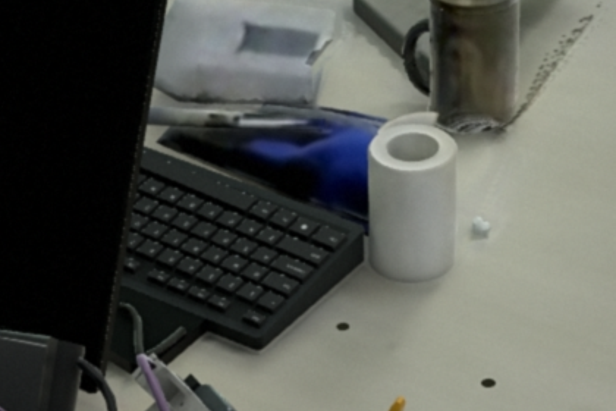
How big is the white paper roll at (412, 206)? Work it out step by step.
Physical size ≈ 13.1 cm
Edges: (412, 113), (412, 283)
Size in pixels = 283 - 113 = 170 px
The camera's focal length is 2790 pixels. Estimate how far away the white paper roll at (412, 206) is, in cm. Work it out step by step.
Distance from the camera = focal length * physical size / size in pixels = 2790 * 13.1 / 170 = 215.0 cm
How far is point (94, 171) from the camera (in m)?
1.88
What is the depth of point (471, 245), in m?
2.17
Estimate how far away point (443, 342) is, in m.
2.08
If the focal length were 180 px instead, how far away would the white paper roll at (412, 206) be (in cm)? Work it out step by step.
Distance from the camera = focal length * physical size / size in pixels = 180 * 13.1 / 170 = 13.9 cm
